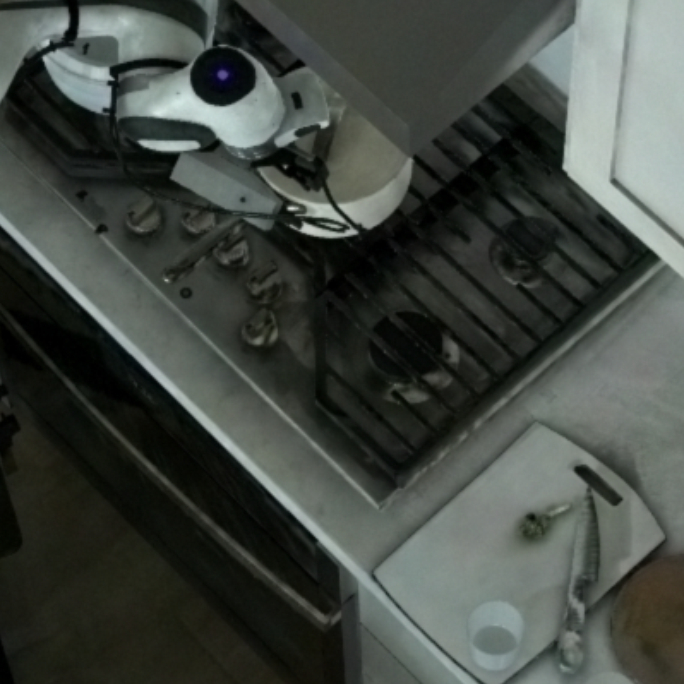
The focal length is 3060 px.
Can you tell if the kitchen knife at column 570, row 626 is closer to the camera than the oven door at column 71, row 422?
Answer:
Yes.
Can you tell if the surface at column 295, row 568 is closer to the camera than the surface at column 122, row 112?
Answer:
No.
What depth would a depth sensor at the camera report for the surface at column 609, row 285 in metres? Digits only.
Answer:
3.78
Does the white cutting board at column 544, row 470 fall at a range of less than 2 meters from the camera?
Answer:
No.
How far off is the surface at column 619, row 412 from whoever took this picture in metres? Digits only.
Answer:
3.76
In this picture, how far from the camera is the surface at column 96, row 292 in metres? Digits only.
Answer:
3.85
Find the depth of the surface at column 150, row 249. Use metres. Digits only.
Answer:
3.87
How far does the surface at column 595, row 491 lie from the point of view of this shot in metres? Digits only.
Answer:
3.70
